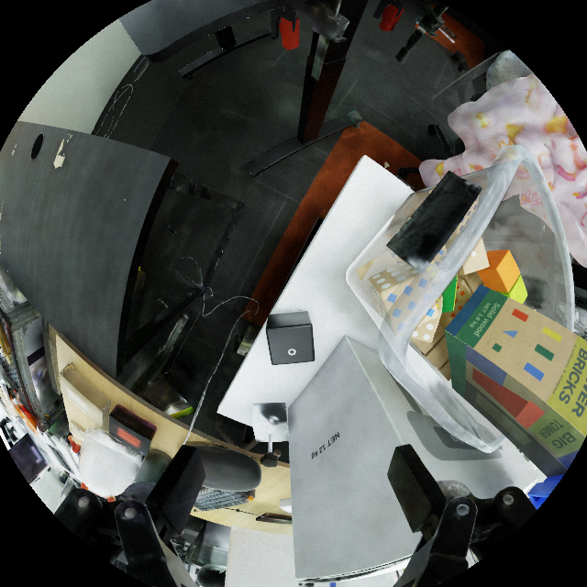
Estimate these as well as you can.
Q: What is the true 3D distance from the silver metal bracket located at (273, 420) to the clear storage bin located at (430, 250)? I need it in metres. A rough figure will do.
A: 0.44 m
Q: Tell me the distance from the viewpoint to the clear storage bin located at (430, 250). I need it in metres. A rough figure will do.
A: 0.16 m
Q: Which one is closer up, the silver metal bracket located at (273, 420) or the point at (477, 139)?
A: the point at (477, 139)
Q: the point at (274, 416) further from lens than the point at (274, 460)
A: yep
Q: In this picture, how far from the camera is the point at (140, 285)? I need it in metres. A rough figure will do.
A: 1.05 m
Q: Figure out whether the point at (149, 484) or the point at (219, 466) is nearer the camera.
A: the point at (149, 484)
